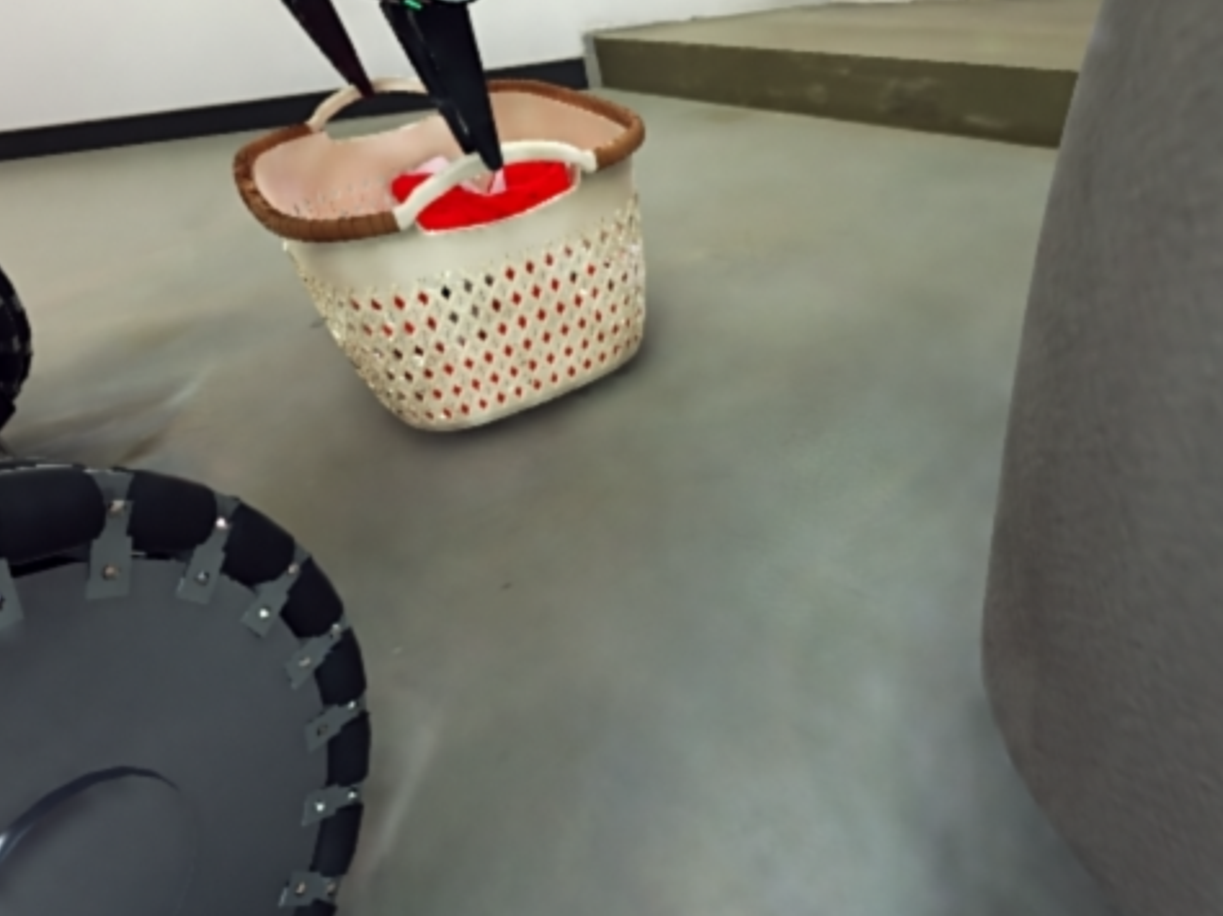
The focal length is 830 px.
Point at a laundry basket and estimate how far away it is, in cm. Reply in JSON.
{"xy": [279, 176], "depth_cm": 61.1}
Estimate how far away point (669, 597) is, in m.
0.397
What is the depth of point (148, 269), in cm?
88.2
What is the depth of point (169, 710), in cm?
21.7
